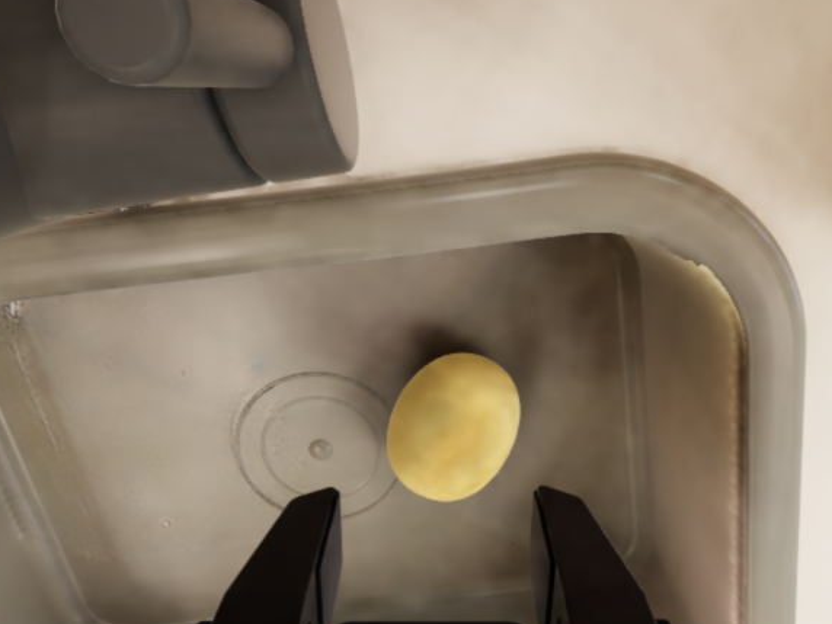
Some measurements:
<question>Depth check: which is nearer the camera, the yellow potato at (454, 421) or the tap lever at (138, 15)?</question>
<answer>tap lever</answer>
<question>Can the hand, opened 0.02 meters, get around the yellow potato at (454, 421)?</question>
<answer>no</answer>
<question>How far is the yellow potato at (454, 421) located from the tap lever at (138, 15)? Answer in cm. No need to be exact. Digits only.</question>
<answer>14</answer>
